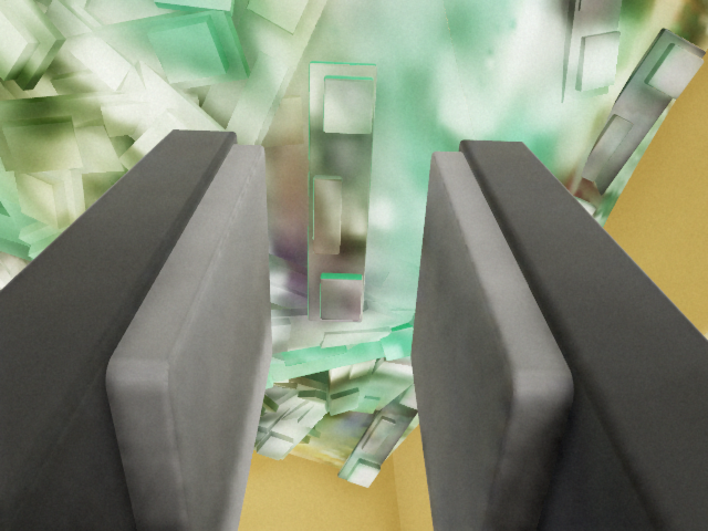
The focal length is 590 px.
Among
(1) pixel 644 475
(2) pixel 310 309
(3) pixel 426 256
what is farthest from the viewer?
(2) pixel 310 309

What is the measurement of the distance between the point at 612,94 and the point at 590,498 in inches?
3.58

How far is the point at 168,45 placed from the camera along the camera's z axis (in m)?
0.069

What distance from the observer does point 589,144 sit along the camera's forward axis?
4.09 inches

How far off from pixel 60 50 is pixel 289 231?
0.039m

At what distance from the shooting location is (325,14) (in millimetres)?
78

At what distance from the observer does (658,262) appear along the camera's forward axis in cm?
10.6

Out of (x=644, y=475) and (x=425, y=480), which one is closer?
(x=644, y=475)

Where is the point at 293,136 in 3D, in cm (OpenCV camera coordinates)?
(-0.9, -1.8, 8.3)

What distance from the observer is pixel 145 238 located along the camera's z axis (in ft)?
0.127

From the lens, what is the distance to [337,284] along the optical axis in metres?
0.089

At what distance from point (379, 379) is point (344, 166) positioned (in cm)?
6.0

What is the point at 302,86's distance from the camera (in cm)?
8.1

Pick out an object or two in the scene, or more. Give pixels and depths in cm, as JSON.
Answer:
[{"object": "translucent bar", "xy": [350, 149], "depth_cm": 8.1}]

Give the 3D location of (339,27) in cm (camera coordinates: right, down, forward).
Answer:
(-0.2, -3.2, 7.9)

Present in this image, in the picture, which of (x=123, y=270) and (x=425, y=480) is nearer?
(x=123, y=270)

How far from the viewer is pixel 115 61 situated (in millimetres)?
72
